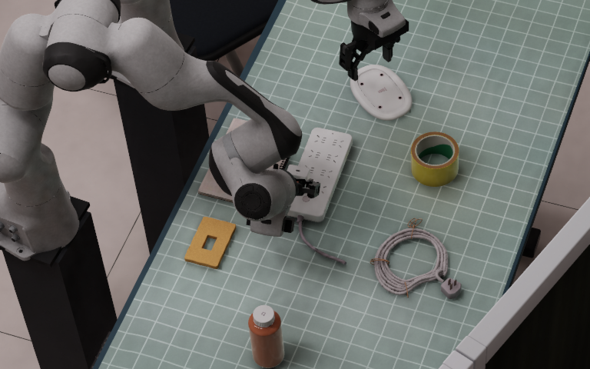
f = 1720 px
Operator: please estimate depth for the point at (160, 1)
Measure in cm. Roughly is fine. Spell it out.
Robot: Three hundred sixty-five centimetres.
Operator: Tell me how far into the scene the yellow sponge block seen at (206, 228) sits, measured from the camera. Measure in cm. Roughly is fine. Spell it out.
Robot: Three hundred fifty-five centimetres.
Operator: What is the distance between the camera and the coiled cable seen at (446, 288)? Measure in cm. Roughly is fine. Spell it out.
Robot: Three hundred forty-one centimetres.
Operator: hey which is further back, the point at (409, 14) or the brown bottle seen at (267, 351)
Robot: The point at (409, 14).
Operator: Which of the two, the point at (523, 28) or the point at (230, 63), is further from the camera?
Robot: The point at (230, 63).
Operator: Who's closer to the camera, the point at (212, 1) or the point at (201, 250)?
Robot: The point at (201, 250).
Operator: Could you estimate how far the yellow tape roll seen at (441, 140) is from the camera? Measure in cm. Roughly is fine. Spell it out.
Robot: Three hundred sixty centimetres.
Operator: distance from camera to the point at (453, 94)? Measure in cm. Roughly is fine. Spell it out.
Robot: Three hundred seventy-four centimetres.
